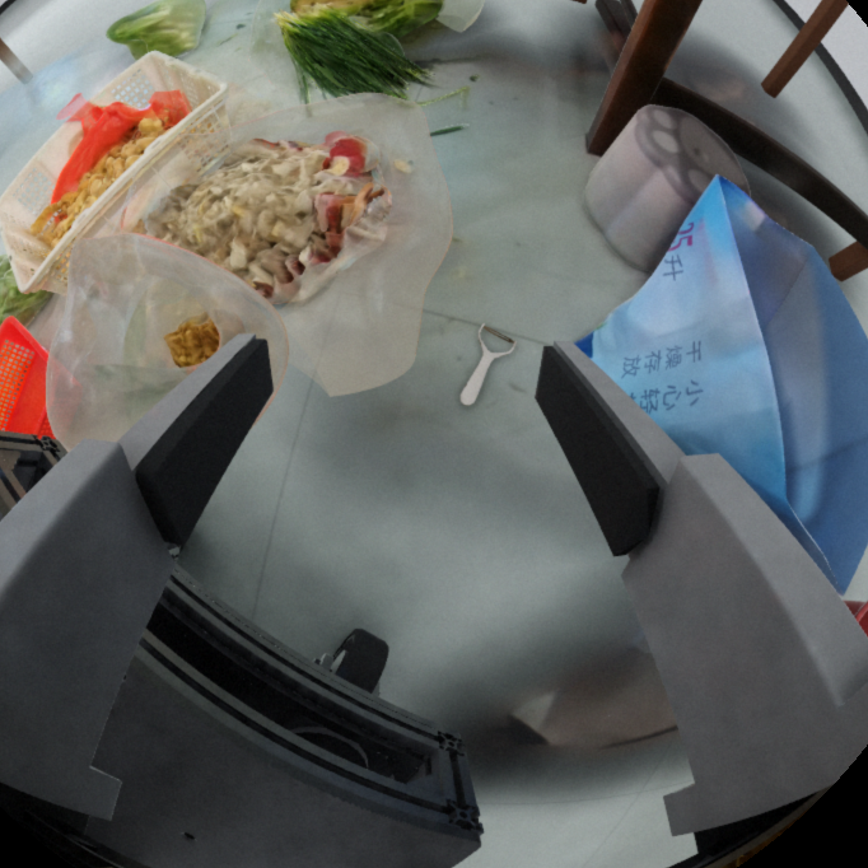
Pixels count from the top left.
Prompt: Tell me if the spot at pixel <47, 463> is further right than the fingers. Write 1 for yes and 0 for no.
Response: 0

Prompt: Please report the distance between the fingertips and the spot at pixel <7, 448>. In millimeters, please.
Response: 383

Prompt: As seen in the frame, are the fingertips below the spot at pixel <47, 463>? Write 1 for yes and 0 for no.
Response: 0

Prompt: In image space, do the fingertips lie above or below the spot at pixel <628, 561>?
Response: above

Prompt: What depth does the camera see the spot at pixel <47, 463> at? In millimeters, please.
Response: 271

